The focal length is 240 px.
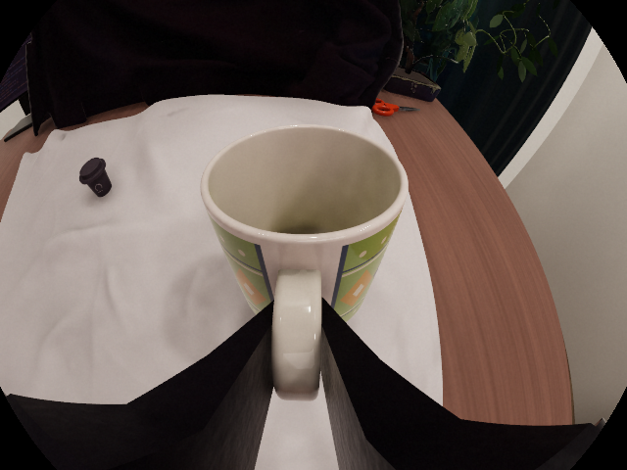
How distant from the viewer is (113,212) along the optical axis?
0.189m

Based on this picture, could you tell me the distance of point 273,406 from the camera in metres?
0.130

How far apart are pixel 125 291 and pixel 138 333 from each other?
3.6 cm

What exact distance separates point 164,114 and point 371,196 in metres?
0.308

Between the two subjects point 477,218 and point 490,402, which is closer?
point 490,402

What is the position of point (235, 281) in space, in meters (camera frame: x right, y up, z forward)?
(-0.060, -0.036, 0.175)

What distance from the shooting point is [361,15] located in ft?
0.809

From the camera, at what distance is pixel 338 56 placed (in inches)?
11.48

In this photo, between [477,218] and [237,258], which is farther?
[477,218]

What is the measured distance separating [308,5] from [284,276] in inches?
15.15

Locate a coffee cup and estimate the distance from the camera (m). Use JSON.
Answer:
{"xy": [296, 189], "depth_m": 0.143}

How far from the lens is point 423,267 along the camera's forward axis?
0.202m

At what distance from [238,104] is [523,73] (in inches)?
32.82

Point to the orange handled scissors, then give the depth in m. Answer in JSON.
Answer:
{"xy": [381, 104], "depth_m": 0.361}

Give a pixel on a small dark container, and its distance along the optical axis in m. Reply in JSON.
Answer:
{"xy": [104, 185], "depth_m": 0.192}

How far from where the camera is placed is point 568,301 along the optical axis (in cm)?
92.0

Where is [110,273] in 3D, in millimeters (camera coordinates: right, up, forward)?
(-172, -33, 150)

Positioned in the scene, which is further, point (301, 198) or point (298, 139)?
point (301, 198)

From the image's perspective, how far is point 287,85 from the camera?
333mm

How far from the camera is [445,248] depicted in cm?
22.3
